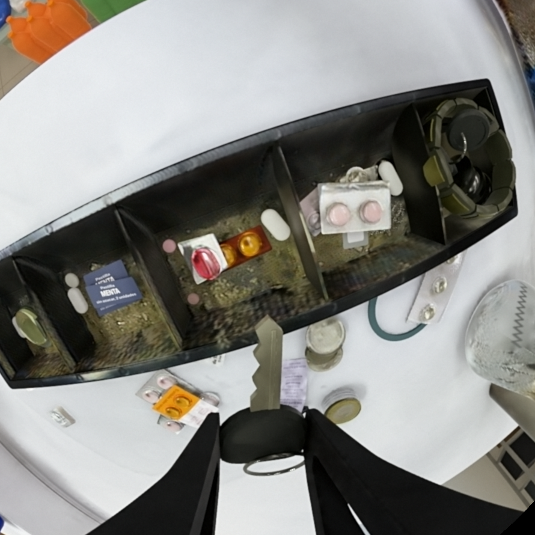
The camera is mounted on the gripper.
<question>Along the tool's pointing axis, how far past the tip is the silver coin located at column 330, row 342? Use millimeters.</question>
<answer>70 mm</answer>
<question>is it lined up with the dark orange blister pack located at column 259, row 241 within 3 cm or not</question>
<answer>No</answer>
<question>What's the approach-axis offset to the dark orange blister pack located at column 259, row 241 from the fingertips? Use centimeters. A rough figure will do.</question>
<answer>7 cm</answer>
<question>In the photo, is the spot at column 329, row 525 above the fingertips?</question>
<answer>No</answer>
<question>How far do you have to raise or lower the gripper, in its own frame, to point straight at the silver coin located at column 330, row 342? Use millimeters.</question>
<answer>Down 15 mm</answer>
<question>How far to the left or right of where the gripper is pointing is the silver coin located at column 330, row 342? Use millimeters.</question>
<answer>Right 46 mm</answer>
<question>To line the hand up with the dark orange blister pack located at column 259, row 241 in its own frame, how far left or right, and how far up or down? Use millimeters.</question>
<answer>Right 3 mm / up 44 mm</answer>
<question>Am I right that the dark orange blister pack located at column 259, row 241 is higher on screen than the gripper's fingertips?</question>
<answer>Yes</answer>
